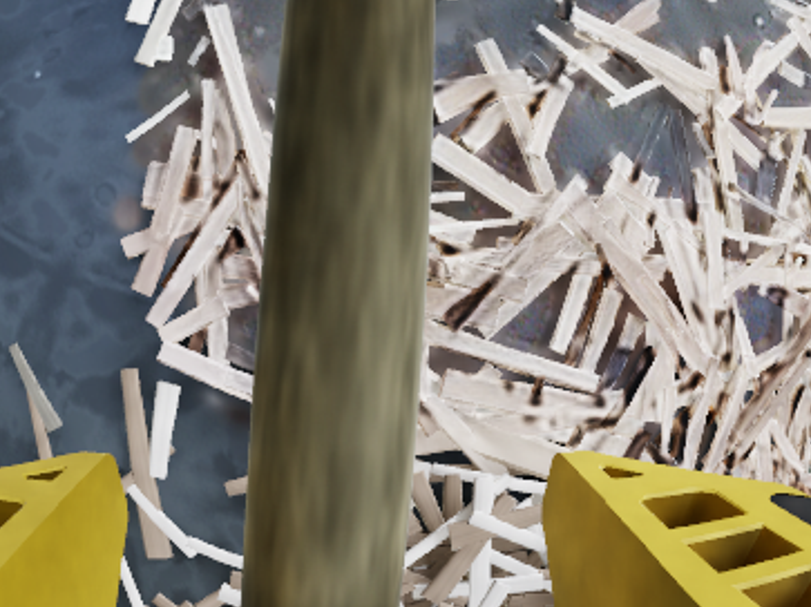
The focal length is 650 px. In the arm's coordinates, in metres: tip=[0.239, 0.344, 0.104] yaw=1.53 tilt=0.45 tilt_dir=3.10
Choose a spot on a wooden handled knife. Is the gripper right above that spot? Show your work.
Wooden handled knife: pixel (376, 21)
Spot straight below the gripper: (335, 440)
Error right in the image ≈ 0.007 m
Error up in the image ≈ 0.069 m
Image right, in the arm's axes = (cos(yaw), sin(yaw)) = (cos(1.53), sin(1.53)) = (0.041, 0.999)
Image up, in the arm's axes = (-sin(yaw), cos(yaw)) = (-0.999, 0.041)
Move = error right · image right + error up · image up = 0.007 · (0.041, 0.999) + 0.069 · (-0.999, 0.041) = (-0.069, 0.010) m
Target = tip + move = (0.239, 0.344) + (-0.069, 0.010) = (0.170, 0.354) m
Distance to move = √((-0.069)² + 0.010²) = 0.070 m
Lined up (within 0.02 m)? 0.070 ≥ 0.02, so no
